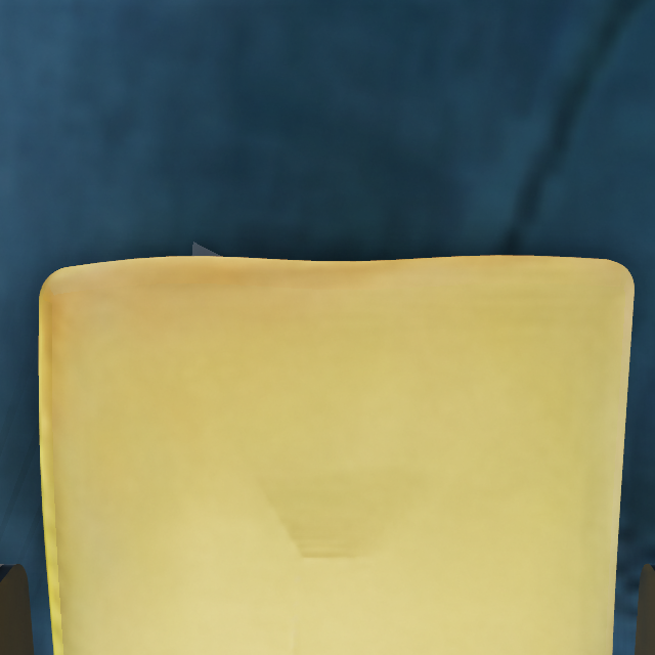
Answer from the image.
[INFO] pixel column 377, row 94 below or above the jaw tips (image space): above
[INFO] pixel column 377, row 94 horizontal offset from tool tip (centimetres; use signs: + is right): 0.6
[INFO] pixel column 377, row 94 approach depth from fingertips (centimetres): 1.3
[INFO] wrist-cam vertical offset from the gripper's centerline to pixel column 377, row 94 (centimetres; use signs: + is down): -7.1
